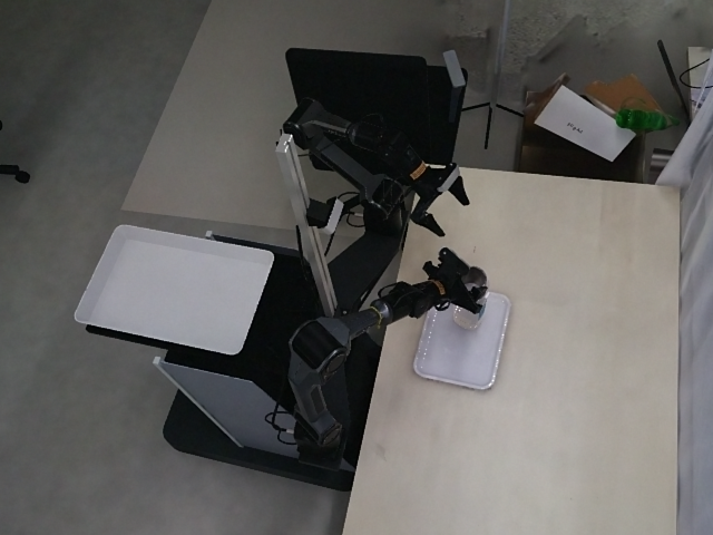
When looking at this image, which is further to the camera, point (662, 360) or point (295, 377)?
point (662, 360)

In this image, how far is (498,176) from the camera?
2181 millimetres

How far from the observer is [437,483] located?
1764 millimetres

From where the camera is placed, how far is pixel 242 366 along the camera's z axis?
6.477 ft

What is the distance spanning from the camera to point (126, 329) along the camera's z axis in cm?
203.6

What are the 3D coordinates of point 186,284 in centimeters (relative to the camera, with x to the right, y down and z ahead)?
(-44.6, 4.5, 208.4)

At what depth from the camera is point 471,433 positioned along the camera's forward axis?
1.81 meters

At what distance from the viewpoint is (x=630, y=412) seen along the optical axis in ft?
5.90

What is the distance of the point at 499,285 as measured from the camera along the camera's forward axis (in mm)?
2005

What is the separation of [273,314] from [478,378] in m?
0.54

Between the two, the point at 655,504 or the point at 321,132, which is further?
the point at 321,132

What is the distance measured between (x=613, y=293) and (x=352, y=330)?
793mm

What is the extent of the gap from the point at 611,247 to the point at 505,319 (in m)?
0.35

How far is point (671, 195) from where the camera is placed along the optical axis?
208.6 centimetres

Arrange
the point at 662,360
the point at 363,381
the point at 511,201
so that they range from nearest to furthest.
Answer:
the point at 662,360 < the point at 511,201 < the point at 363,381

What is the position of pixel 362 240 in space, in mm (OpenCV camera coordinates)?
(16, -71, 2075)

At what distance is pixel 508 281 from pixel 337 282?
43.5cm
